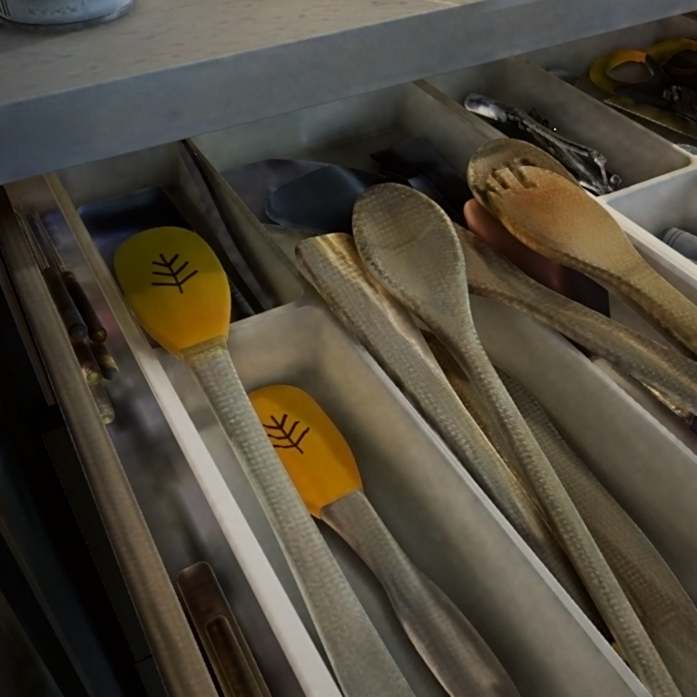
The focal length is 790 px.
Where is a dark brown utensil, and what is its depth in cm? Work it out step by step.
Position in the image: (213, 626)
Endpoints: (203, 644), (239, 627)
Span in pixels = sqrt((239 - 203)^2 + (644 - 627)^2) = 40 px
True span ≈ 1.5 cm
Depth = focal length * true span / span in pixels = 790 * 1.5 / 40 = 29.6 cm
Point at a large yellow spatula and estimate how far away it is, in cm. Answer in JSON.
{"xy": [197, 291], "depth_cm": 39.7}
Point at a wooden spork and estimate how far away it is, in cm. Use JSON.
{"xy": [521, 205], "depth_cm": 42.7}
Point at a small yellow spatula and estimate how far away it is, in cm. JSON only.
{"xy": [474, 669], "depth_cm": 30.1}
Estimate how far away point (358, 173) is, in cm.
58.3
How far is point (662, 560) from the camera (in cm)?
33.4
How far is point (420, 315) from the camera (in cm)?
39.4
